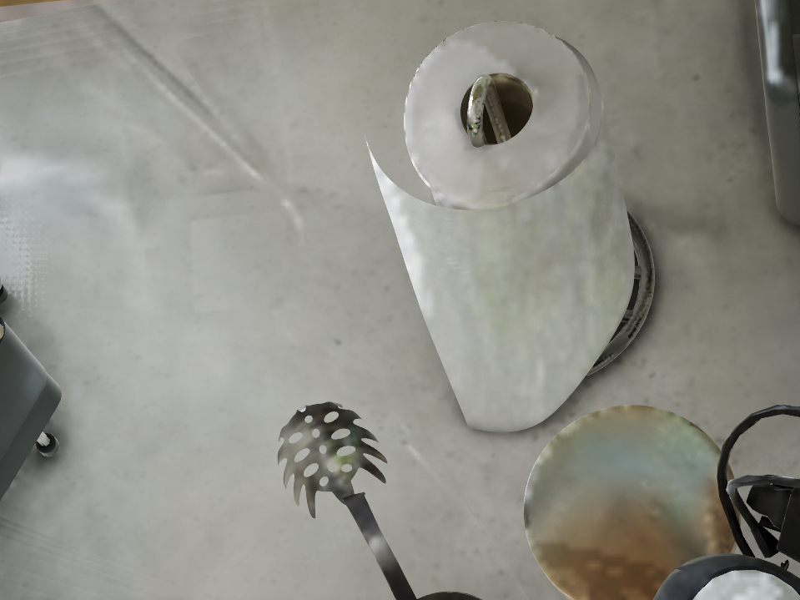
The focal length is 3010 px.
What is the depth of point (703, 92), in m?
1.973
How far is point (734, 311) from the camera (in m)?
1.920
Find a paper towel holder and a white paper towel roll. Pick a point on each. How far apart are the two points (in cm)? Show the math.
Paper towel holder: pixel (641, 252), depth ≈ 193.0 cm
White paper towel roll: pixel (545, 230), depth ≈ 170.1 cm
Difference in the image plane ≈ 6.4 cm
Depth difference = 193.0 - 170.1 = 22.9 cm
Total distance = √(difference in the image plane² + depth difference²) = √(6.4² + 22.9²) = 23.8 cm
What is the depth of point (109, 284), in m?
1.979
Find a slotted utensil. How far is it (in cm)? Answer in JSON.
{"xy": [388, 562], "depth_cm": 167.9}
